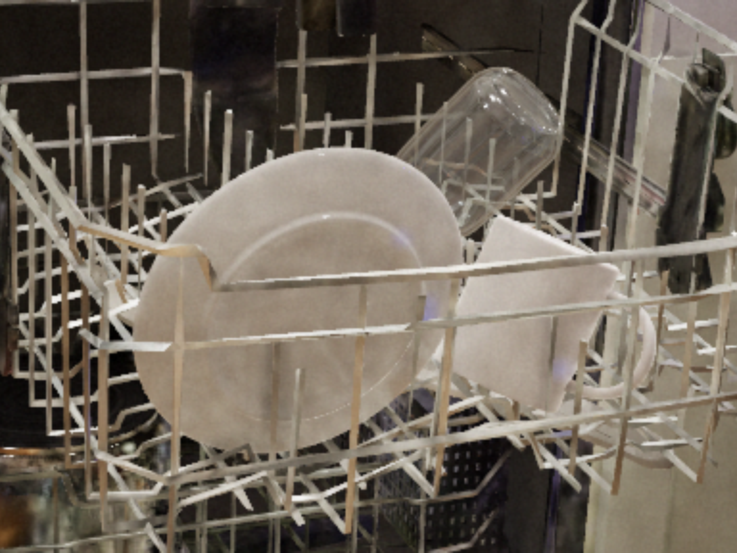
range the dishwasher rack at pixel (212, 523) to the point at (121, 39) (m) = 0.6
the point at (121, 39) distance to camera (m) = 2.2
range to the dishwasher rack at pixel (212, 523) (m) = 1.8
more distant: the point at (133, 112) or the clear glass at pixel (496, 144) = point at (133, 112)
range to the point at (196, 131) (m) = 2.3
